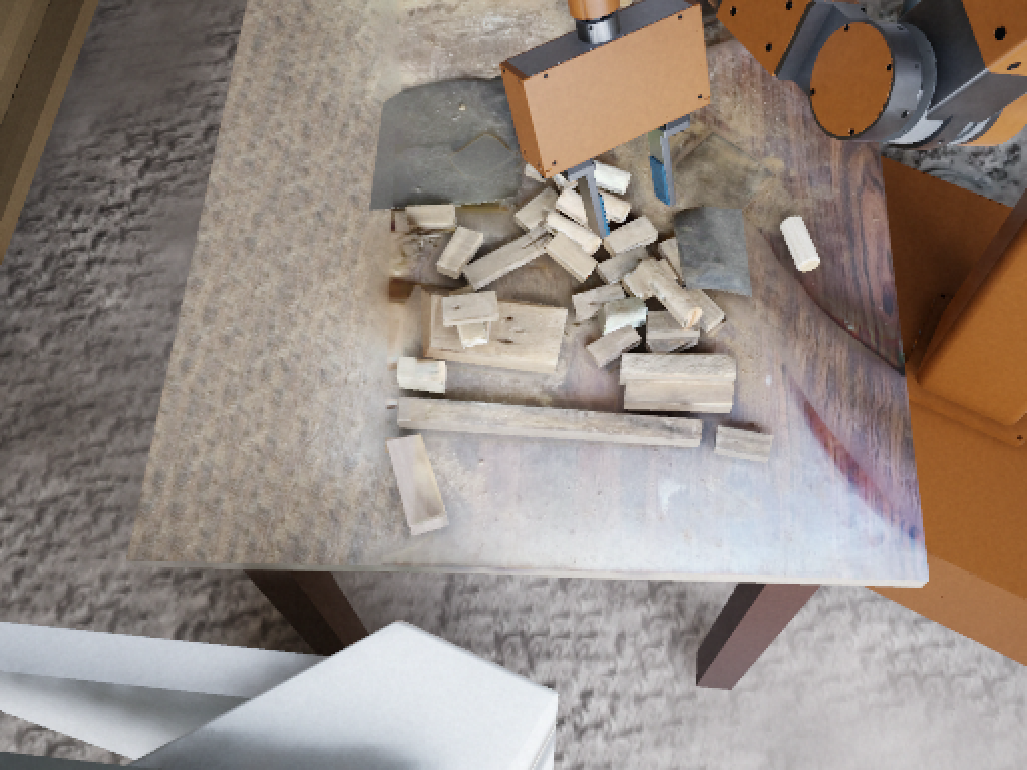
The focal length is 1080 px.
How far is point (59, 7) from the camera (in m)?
1.998
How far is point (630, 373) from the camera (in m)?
0.924
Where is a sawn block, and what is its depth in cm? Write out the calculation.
Pixel: (646, 369)
Endpoints: (620, 368), (736, 368)
Apparent size = 736 - 620 = 116 px
Physical size ~ 9.9 cm
Distance = focal length * physical size / apparent size = 1080 * 9.9 / 116 = 92.2 cm
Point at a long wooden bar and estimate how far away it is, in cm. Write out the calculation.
Pixel: (478, 424)
Endpoints: (397, 411), (701, 432)
Apparent size = sqrt((701 - 397)**2 + (432 - 411)**2) = 305 px
Physical size ~ 25.8 cm
Distance = focal length * physical size / apparent size = 1080 * 25.8 / 305 = 91.4 cm
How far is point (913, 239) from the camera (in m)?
1.563
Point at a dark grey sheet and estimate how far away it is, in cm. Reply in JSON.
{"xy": [450, 133], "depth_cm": 106.8}
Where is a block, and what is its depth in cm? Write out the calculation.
Pixel: (622, 237)
Endpoints: (605, 249), (653, 225)
Apparent size = sqrt((653 - 605)**2 + (249 - 225)**2) = 54 px
Physical size ~ 5.0 cm
Distance = focal length * physical size / apparent size = 1080 * 5.0 / 54 = 100.0 cm
